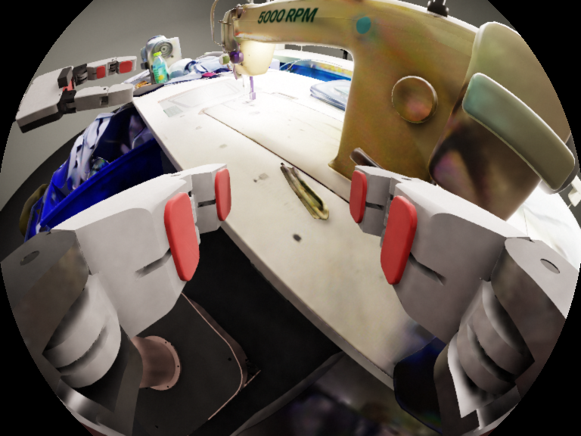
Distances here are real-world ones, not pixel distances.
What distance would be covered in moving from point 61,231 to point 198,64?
0.955m

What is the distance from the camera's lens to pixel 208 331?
0.534 meters

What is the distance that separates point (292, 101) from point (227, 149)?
23.9 centimetres

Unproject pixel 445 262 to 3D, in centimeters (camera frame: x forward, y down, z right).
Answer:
(4.3, 1.2, 4.2)

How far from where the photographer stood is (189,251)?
6.8cm

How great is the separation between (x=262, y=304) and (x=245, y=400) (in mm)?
449

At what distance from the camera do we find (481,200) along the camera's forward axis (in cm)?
12.2

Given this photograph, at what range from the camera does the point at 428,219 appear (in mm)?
47

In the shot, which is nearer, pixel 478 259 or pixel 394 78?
pixel 478 259

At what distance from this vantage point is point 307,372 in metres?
0.662

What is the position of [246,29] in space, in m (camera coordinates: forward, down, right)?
(0.210, -0.288, -0.068)

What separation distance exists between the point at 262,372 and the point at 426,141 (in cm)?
89.7

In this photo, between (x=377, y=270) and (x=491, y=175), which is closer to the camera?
(x=491, y=175)

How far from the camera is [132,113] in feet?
2.299

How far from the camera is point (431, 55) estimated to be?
0.322 feet

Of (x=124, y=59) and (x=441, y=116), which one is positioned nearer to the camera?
(x=441, y=116)

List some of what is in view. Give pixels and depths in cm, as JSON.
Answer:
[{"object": "clear sewing template", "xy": [170, 108], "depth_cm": 40.0}, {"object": "folded olive strip", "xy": [316, 212], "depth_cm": 20.8}, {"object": "green plastic bottle", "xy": [158, 63], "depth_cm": 54.4}]

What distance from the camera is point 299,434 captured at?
0.269m
